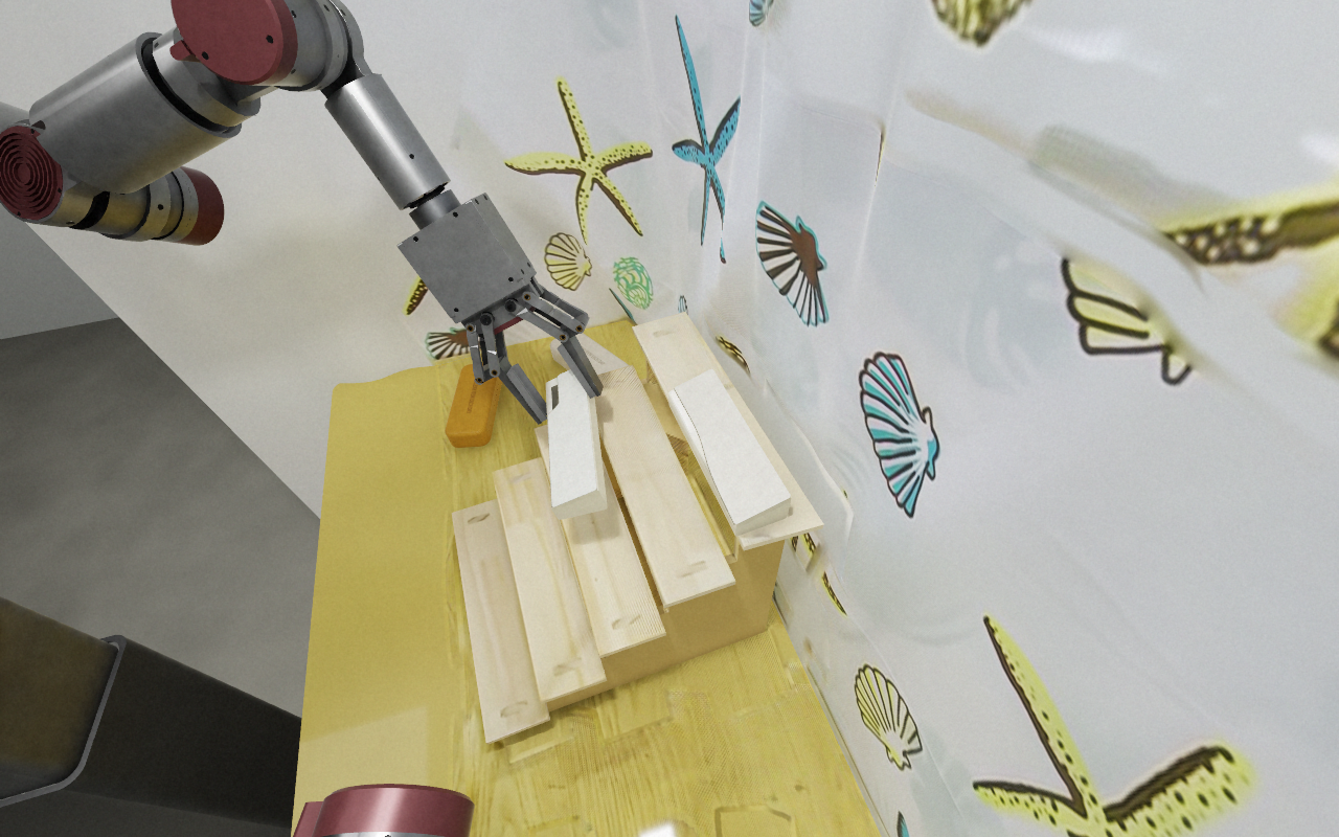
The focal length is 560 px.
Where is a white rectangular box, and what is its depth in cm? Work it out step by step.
Location: (767, 499)
Edge pixels: (700, 467), (756, 439)
Size in pixels = √((756 - 700)² + (467 - 439)²) = 63 px
True size ≈ 5.6 cm
Depth = focal length · true size / size in pixels = 560 · 5.6 / 63 = 49.8 cm
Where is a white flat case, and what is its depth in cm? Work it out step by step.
Location: (569, 402)
Edge pixels: (548, 446), (599, 440)
Size in pixels = √((599 - 548)² + (446 - 440)²) = 51 px
True size ≈ 4.9 cm
Depth = focal length · true size / size in pixels = 560 · 4.9 / 51 = 53.8 cm
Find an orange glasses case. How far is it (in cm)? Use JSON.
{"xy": [467, 404], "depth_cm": 92.2}
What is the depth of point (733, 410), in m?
0.52
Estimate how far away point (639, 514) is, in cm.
55.6
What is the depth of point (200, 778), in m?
0.72
